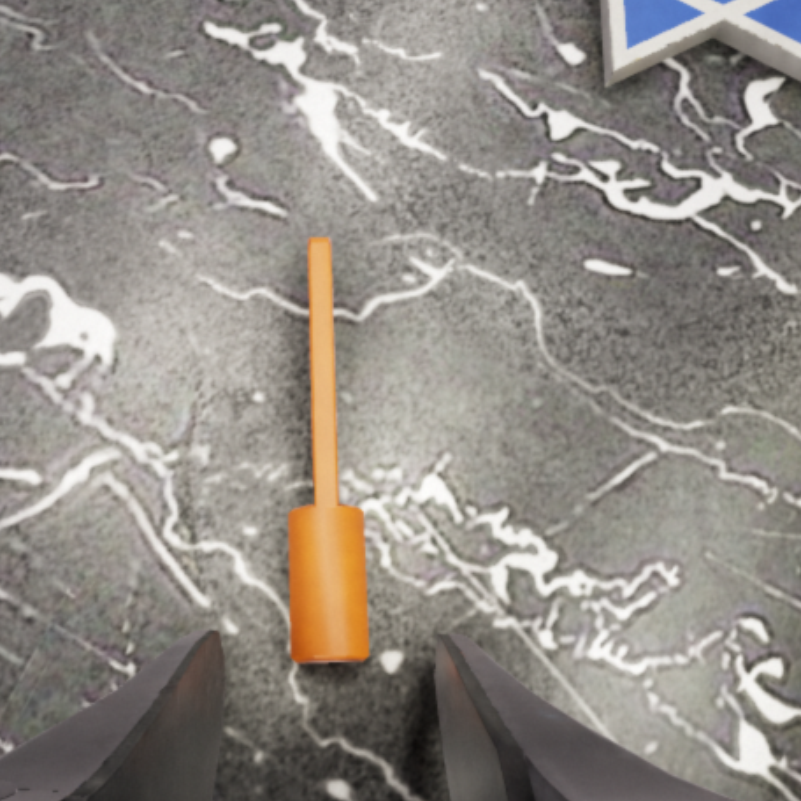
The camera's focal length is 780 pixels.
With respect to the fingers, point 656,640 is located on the right.
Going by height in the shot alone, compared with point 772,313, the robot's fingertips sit lower.
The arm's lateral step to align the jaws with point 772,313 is 4.1 inches to the right.
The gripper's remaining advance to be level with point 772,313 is 2.8 inches.
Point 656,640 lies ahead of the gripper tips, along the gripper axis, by 0.3 inches.
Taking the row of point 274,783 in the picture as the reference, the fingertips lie above it.
